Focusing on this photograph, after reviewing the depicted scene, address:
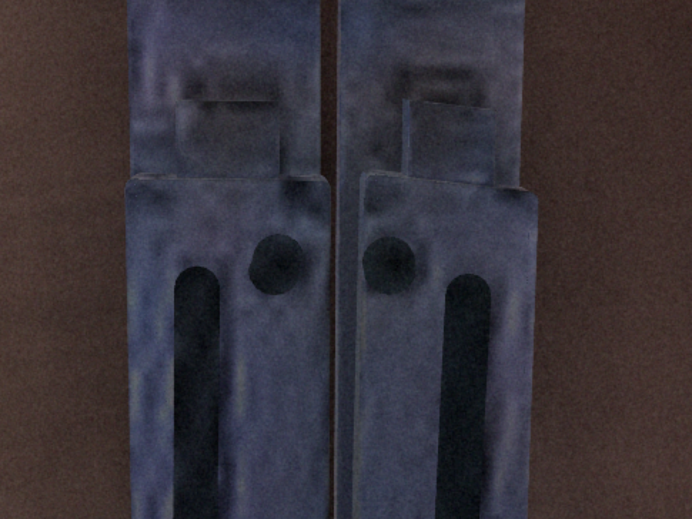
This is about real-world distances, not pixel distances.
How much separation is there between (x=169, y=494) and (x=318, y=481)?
22 millimetres

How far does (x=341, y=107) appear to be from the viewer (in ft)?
0.53

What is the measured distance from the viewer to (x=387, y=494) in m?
0.16

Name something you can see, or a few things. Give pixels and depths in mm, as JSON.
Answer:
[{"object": "folded laptop stand", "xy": [251, 409], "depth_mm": 157}]

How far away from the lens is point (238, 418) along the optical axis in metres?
0.16

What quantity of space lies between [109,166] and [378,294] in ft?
0.29

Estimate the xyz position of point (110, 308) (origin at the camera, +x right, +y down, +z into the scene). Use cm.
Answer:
(-5.0, 1.0, 22.4)

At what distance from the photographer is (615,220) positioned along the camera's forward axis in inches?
8.93

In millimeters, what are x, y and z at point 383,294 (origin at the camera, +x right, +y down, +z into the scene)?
(5, 5, 155)

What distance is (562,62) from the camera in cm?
22.2

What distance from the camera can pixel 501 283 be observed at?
0.16 m

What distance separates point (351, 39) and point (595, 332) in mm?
101

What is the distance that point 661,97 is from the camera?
0.22 meters

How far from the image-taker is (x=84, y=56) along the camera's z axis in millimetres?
217
